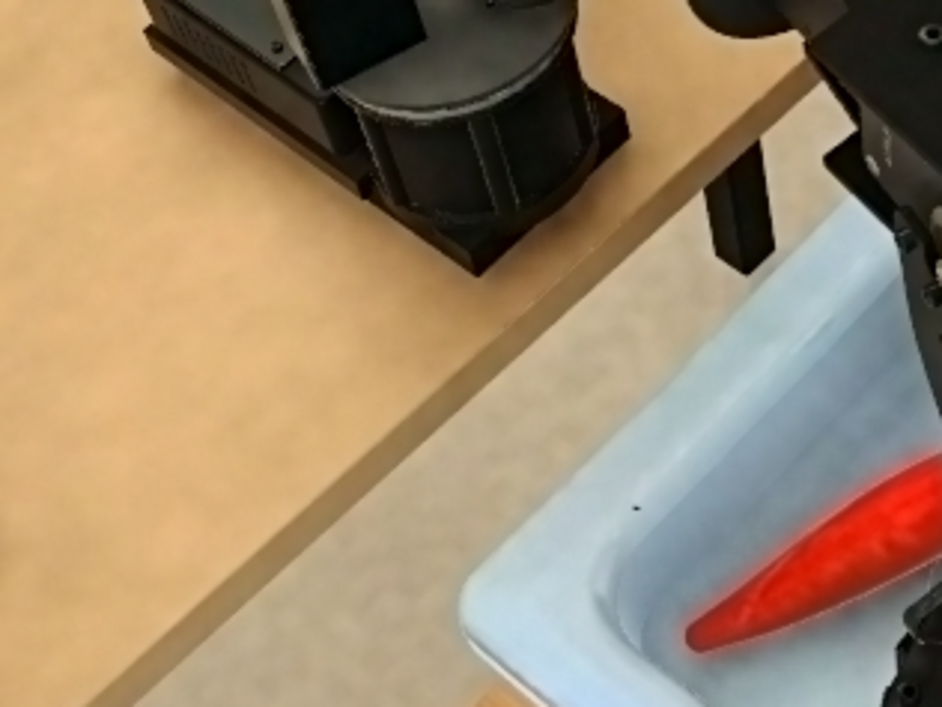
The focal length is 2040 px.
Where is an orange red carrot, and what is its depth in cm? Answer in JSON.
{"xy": [839, 562], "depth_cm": 59.6}
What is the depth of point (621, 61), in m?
0.825
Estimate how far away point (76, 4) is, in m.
0.888
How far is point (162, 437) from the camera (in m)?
0.756
